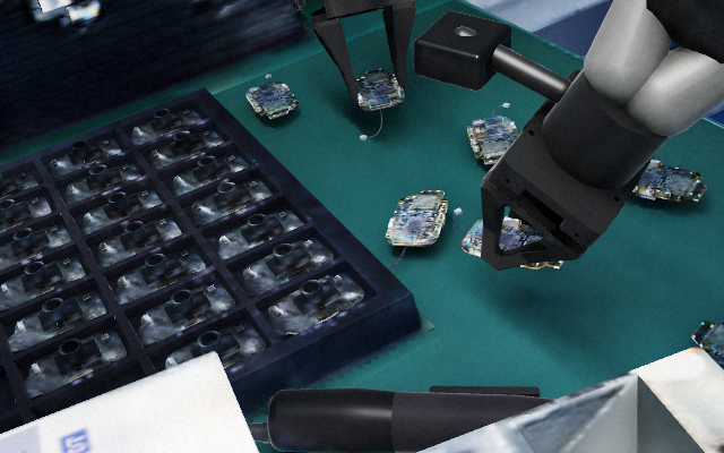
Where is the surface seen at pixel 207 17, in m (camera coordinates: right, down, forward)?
(-0.155, -0.210, 0.966)

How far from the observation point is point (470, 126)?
0.787 metres

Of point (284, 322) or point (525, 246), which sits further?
point (284, 322)

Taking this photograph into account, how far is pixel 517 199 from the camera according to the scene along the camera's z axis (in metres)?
0.518

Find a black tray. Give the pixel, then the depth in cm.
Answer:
(378,319), 60.7 cm

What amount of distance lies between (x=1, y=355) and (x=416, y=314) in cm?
27.3

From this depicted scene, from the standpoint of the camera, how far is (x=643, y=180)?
2.273ft

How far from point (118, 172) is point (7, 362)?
0.221 meters

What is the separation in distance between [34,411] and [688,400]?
0.397 meters

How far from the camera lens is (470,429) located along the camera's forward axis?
517mm

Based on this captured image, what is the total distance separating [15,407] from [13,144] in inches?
15.78

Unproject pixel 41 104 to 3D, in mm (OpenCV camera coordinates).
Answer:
(-307, -117, 921)

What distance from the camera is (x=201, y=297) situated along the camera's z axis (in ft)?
2.111

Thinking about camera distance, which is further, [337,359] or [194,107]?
[194,107]

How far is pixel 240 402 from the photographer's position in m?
0.581

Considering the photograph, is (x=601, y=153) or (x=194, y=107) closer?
(x=601, y=153)

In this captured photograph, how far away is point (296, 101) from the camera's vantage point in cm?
87.8

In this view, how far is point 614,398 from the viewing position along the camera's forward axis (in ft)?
1.234
